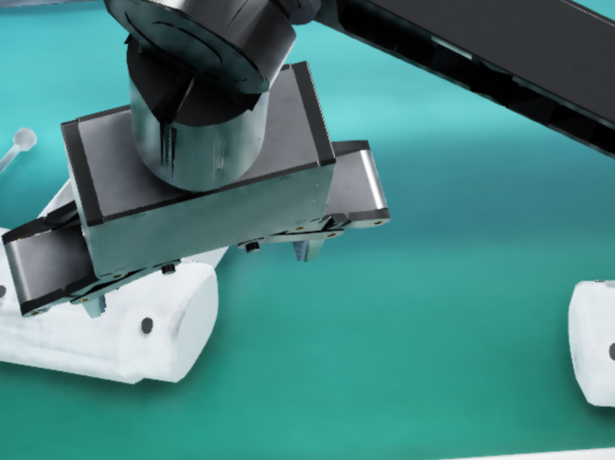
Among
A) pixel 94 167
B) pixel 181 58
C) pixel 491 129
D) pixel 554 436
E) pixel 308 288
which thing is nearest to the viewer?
pixel 181 58

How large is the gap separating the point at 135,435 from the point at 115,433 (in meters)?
0.011

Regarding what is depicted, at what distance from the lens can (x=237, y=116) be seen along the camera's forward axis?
31.48 inches

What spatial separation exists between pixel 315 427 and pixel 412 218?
0.541 ft

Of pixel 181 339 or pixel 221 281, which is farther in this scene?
pixel 221 281

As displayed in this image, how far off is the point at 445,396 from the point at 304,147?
1.293 ft

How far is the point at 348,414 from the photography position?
127.1cm

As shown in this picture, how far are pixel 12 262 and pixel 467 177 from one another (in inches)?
17.08

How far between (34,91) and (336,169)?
47.8 centimetres

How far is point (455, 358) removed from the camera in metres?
1.296

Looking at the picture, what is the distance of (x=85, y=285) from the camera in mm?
1004

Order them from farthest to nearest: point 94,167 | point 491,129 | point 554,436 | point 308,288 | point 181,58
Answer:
point 491,129 → point 308,288 → point 554,436 → point 94,167 → point 181,58

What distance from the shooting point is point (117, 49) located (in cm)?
150.7

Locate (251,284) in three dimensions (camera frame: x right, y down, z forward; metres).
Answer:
(-0.030, 0.029, 1.346)

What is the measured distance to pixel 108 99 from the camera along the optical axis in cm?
147.2

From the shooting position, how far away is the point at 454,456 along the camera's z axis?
1245 mm

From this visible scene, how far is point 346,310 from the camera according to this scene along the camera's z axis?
1.327 m

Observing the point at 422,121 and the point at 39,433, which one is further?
the point at 422,121

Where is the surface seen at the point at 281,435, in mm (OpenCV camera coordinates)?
(-13, 103, 1262)

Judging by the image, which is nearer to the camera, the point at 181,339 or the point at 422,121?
the point at 181,339

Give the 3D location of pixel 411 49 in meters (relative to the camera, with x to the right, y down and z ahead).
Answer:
(0.032, -0.056, 0.777)

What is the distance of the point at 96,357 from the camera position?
4.166 ft

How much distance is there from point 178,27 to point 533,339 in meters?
0.583
